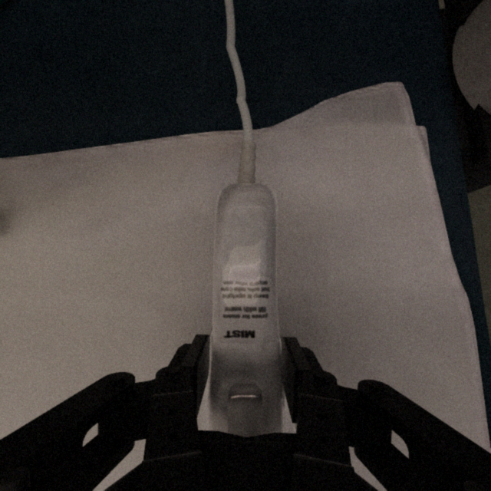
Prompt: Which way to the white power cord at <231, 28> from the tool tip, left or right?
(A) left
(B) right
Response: A

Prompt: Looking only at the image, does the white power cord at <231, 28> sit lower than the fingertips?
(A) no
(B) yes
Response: A

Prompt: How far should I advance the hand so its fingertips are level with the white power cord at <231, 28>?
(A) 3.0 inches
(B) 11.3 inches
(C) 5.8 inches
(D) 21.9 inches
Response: A

